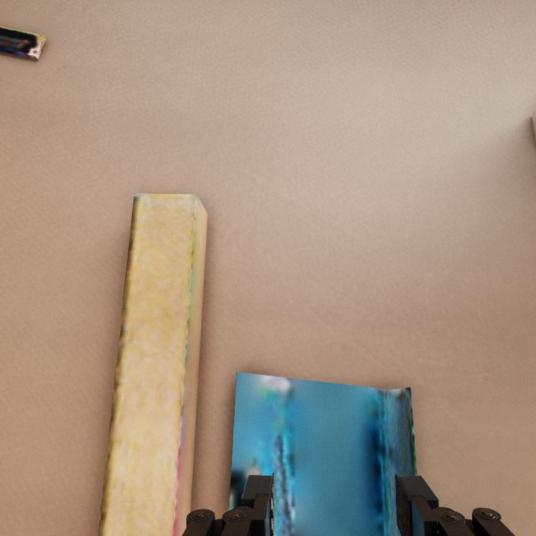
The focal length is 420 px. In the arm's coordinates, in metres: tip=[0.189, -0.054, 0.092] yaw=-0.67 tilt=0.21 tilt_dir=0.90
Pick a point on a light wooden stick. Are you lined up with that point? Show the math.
Light wooden stick: at (169, 395)
Spot straight below the gripper: (322, 459)
Error right in the picture ≈ -0.071 m
Error up in the picture ≈ 0.032 m
Picture right, in the arm's axes = (cos(yaw), sin(yaw)) = (cos(-0.67), sin(-0.67)) = (0.784, -0.621)
Picture up, in the arm's axes = (-sin(yaw), cos(yaw)) = (0.621, 0.784)
Move = error right × picture right + error up × picture up = -0.071 × (0.784, -0.621) + 0.032 × (0.621, 0.784) = (-0.036, 0.069) m
Goal = tip + move = (0.189, -0.054) + (-0.036, 0.069) = (0.153, 0.015) m
Length of the move = √((-0.036)² + 0.069²) = 0.078 m
Lined up (within 0.02 m)? 0.078 ≥ 0.02, so no
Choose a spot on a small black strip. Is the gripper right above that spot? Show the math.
Small black strip: at (8, 39)
Spot straight below the gripper: (322, 459)
Error right in the picture ≈ -0.202 m
Error up in the picture ≈ 0.255 m
Picture right, in the arm's axes = (cos(yaw), sin(yaw)) = (cos(-0.67), sin(-0.67)) = (0.784, -0.621)
Picture up, in the arm's axes = (-sin(yaw), cos(yaw)) = (0.621, 0.784)
Move = error right × picture right + error up × picture up = -0.202 × (0.784, -0.621) + 0.255 × (0.621, 0.784) = (0.000, 0.325) m
Goal = tip + move = (0.189, -0.054) + (0.000, 0.325) = (0.189, 0.271) m
Length of the move = √(0.000² + 0.325²) = 0.325 m
Lined up (within 0.02 m)? 0.325 ≥ 0.02, so no
